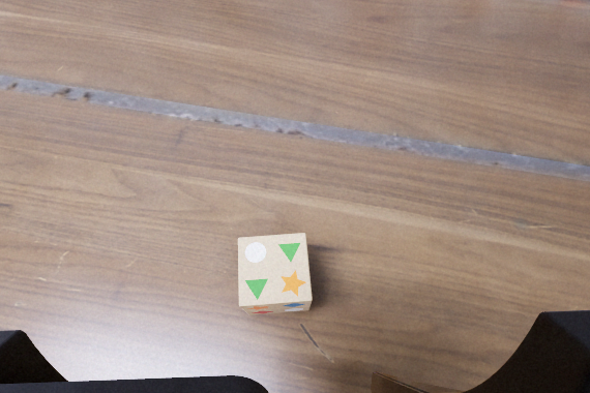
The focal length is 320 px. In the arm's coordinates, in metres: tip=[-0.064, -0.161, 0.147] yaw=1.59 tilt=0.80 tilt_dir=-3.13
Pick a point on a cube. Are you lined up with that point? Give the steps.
Cube: pixel (273, 272)
Where the gripper would land if lowered vertically: (293, 373)
Gap right in the picture ≈ -0.011 m
Gap up in the picture ≈ 0.066 m
Picture right, in the arm's axes = (cos(yaw), sin(yaw)) = (cos(1.59), sin(1.59)) = (-0.019, 1.000)
Picture up, in the arm's axes = (-sin(yaw), cos(yaw)) = (-1.000, -0.019)
Move = gap right × picture right + gap up × picture up = -0.011 × (-0.019, 1.000) + 0.066 × (-1.000, -0.019) = (-0.066, -0.012) m
New position = tip + move = (-0.064, -0.161) + (-0.066, -0.012) = (-0.130, -0.173) m
Length of the move = √((-0.066)² + (-0.012)²) = 0.067 m
Lined up (within 0.02 m)? 0.067 ≥ 0.02, so no
